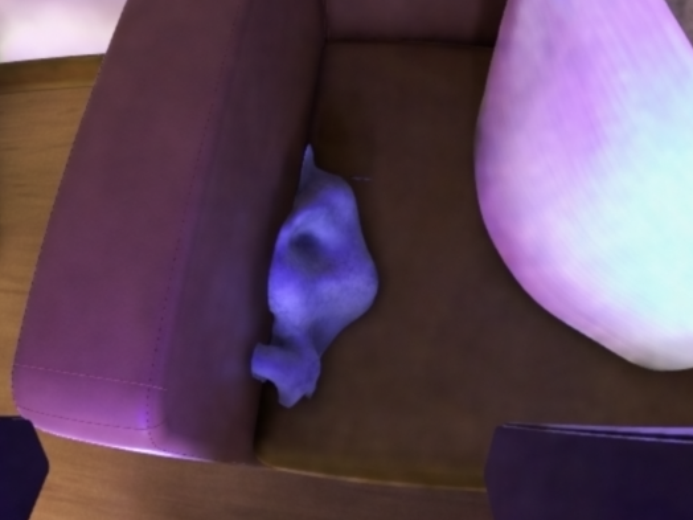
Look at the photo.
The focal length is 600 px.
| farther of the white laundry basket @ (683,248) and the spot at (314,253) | the spot at (314,253) |
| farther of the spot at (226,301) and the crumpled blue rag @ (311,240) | the crumpled blue rag @ (311,240) |
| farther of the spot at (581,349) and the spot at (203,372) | the spot at (581,349) |
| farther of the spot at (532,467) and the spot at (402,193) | the spot at (402,193) |
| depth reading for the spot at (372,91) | 0.642 m |
